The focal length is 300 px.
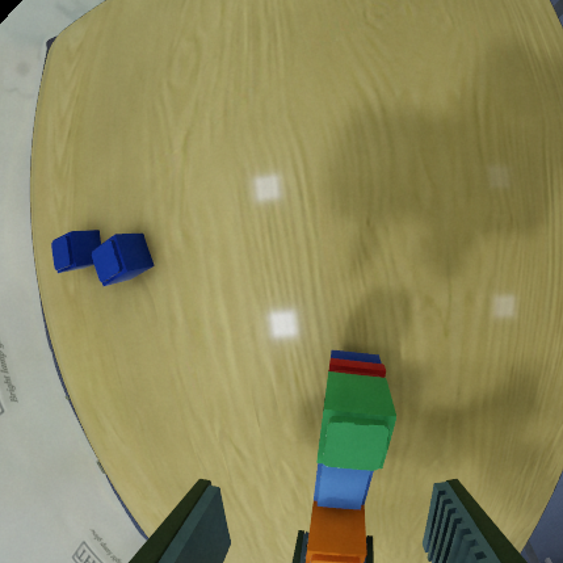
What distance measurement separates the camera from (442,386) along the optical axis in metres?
0.22

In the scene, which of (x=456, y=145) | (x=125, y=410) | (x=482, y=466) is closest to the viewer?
(x=456, y=145)

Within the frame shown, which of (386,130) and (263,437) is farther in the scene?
(263,437)

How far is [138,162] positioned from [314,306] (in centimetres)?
20.6

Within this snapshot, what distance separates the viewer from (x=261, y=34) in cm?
20.7

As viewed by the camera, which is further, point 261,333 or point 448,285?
point 261,333

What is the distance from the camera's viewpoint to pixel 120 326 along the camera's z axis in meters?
0.27

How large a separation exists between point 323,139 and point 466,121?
116mm

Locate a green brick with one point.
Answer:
(351, 429)

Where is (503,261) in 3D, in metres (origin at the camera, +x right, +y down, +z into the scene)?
(0.173, -0.020, 0.193)

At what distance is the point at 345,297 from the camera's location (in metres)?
0.22

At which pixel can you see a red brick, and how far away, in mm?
[365, 370], 155 mm

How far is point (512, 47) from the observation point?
0.519 feet

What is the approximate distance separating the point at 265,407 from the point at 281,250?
138 mm

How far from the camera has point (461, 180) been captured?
0.631ft

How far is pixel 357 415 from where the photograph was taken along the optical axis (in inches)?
4.52

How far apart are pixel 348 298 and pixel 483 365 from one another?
0.435ft

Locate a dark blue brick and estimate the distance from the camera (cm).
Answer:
(130,256), 22.6 cm

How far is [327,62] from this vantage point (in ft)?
0.66

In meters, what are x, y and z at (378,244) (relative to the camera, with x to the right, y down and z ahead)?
(0.071, -0.028, 0.213)
